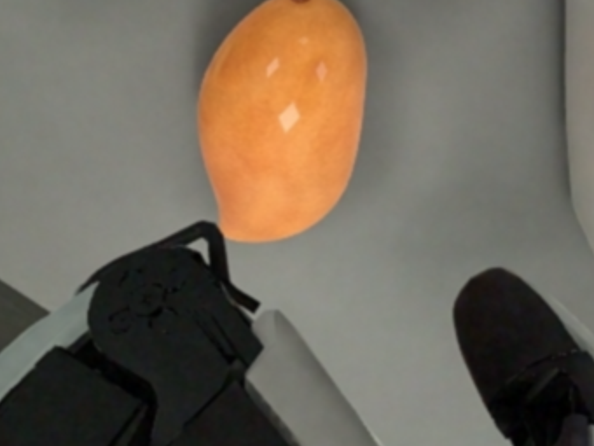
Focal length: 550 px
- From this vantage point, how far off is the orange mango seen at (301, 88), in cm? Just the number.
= 18.2
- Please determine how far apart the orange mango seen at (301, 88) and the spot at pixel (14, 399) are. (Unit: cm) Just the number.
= 13.9
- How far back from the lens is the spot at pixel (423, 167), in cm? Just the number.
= 27.9
